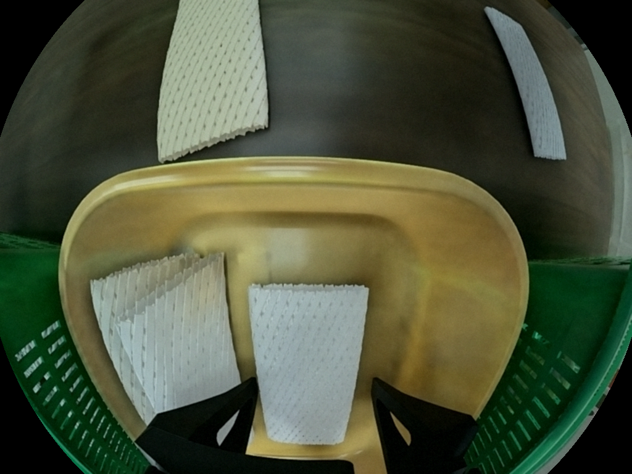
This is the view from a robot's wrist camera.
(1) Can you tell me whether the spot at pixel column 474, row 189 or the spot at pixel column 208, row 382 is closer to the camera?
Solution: The spot at pixel column 474, row 189, it seems.
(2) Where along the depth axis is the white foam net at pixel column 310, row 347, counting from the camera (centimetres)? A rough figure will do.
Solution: That's 11 cm.
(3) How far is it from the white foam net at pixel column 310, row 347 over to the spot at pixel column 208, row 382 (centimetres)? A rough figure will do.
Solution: Looks like 6 cm.
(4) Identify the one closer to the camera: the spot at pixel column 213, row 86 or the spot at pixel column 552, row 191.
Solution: Closer: the spot at pixel column 213, row 86
